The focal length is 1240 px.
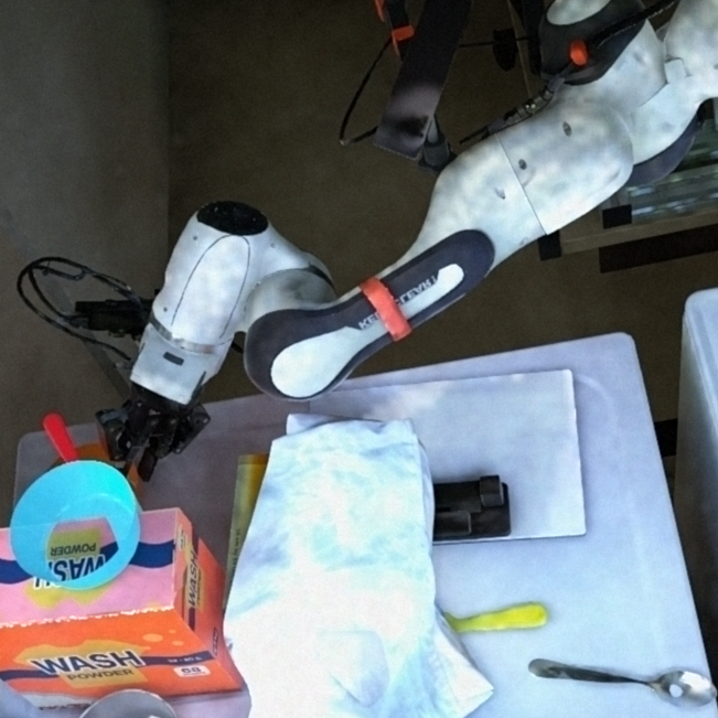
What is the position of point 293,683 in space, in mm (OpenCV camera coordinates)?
(-61, 304, 1153)

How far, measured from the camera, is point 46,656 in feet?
3.83

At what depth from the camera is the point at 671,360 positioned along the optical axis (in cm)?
241.8

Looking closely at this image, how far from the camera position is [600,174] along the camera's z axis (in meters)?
1.18

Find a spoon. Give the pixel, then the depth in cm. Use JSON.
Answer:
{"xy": [703, 693], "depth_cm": 115.7}

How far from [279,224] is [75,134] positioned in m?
0.60

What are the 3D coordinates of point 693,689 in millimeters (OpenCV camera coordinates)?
(314, 311, 1165)

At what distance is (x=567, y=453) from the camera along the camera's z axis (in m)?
1.32

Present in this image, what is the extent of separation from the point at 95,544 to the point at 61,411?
3.214ft

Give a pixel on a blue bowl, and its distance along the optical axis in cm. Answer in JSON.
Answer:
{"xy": [57, 499], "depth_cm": 114.8}

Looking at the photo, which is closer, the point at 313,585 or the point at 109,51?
the point at 313,585

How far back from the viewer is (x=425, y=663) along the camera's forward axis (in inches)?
47.41

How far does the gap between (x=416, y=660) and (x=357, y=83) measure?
2.03 meters

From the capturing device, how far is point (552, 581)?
1257 mm

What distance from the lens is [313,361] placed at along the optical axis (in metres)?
1.17

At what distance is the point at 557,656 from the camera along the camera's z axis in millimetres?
1214

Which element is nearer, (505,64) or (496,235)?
(496,235)

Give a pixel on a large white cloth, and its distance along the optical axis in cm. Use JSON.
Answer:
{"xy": [311, 663], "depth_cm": 115.4}

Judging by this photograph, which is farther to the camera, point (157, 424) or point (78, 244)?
point (78, 244)

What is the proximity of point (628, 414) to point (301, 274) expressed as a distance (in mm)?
387
